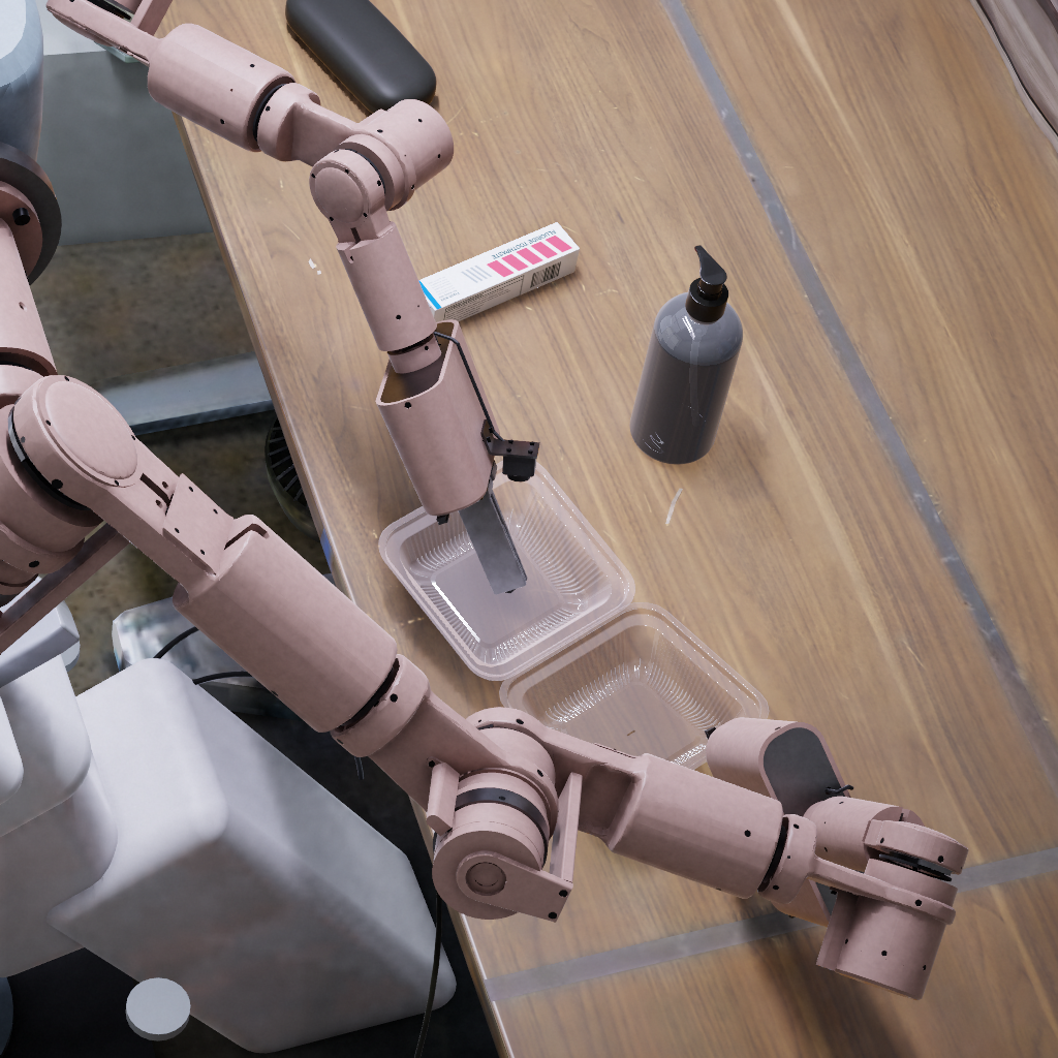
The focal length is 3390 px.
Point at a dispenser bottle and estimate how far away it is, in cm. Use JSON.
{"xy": [663, 397], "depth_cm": 263.6}
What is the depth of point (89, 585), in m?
3.623
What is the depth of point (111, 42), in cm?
254.5
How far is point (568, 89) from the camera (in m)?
2.935
